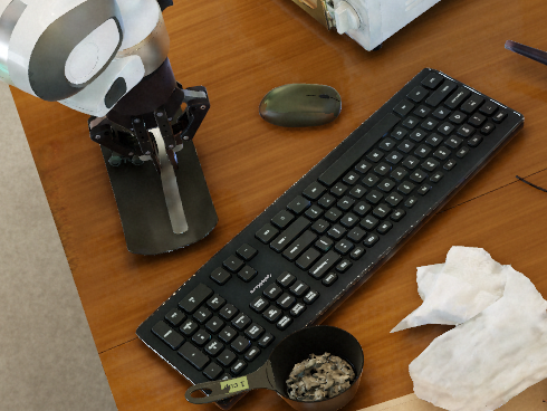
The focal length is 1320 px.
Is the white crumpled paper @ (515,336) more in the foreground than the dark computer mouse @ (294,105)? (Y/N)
Y.
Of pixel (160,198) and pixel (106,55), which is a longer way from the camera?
Pixel (160,198).
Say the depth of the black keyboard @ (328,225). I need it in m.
1.36 m.
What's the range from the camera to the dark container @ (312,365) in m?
1.27 m.
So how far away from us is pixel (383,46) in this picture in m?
1.53 m.
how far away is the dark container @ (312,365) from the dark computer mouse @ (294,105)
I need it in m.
0.33 m.
